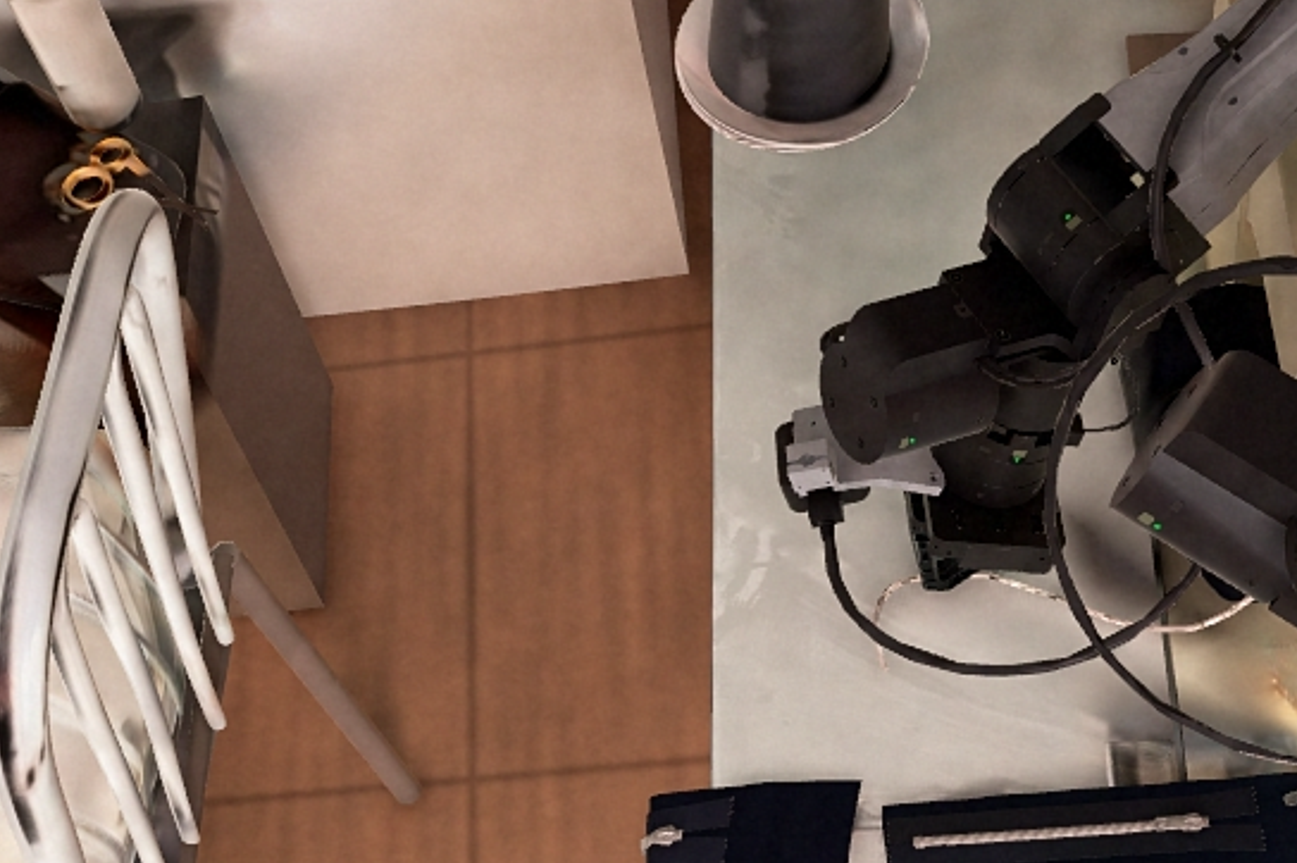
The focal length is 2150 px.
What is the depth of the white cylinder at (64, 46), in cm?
182.3
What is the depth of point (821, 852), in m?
1.06
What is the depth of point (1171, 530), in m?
0.70
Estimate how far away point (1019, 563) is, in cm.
103.1
